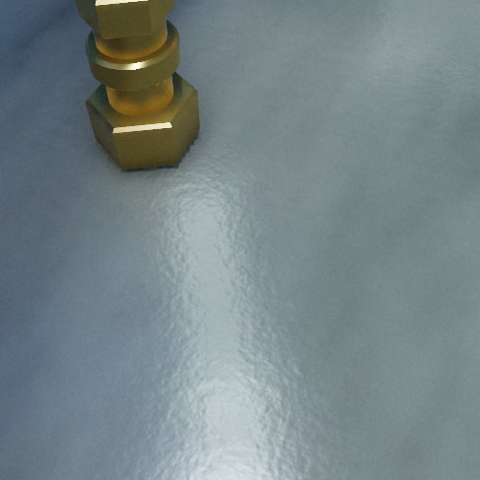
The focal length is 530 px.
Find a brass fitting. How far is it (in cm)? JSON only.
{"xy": [120, 14], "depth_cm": 12.3}
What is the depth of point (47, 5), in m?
0.214
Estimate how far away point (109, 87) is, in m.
0.139
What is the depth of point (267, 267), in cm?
13.8
